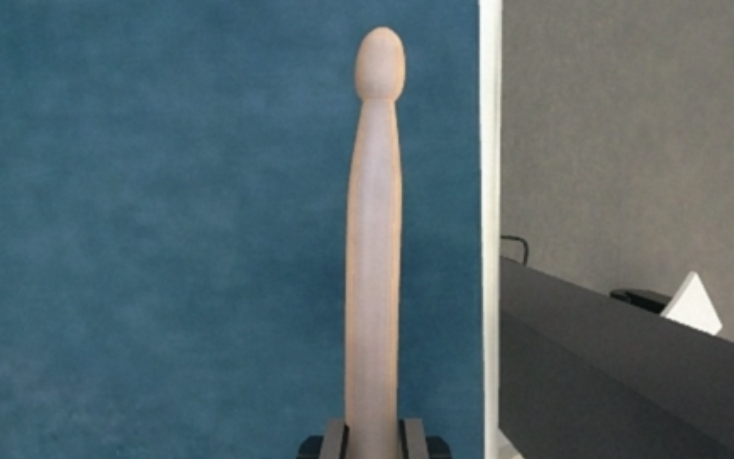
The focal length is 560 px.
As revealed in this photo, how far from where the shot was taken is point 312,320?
8.71 inches

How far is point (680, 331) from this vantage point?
1.629ft

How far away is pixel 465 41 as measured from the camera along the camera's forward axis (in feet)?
0.722

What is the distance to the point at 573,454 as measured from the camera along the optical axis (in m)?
0.453

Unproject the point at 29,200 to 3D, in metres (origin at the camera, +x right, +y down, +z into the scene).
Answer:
(-0.121, -0.010, 0.204)

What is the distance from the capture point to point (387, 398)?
154 mm

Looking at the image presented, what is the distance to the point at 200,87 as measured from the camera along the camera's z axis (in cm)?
20.8

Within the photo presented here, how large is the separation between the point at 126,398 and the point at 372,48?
161mm

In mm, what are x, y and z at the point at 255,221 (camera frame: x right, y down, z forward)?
(-43, -3, 215)

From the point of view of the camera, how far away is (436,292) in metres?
0.227

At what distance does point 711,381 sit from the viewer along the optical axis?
0.376 meters

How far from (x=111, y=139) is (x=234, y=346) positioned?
0.089 metres

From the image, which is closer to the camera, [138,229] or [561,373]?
[138,229]

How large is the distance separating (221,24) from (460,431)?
0.612ft

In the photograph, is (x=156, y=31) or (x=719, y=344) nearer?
(x=156, y=31)

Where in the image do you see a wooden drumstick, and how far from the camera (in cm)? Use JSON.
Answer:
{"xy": [363, 307], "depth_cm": 14.9}

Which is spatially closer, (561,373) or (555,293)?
(561,373)

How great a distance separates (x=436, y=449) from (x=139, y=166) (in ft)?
0.470
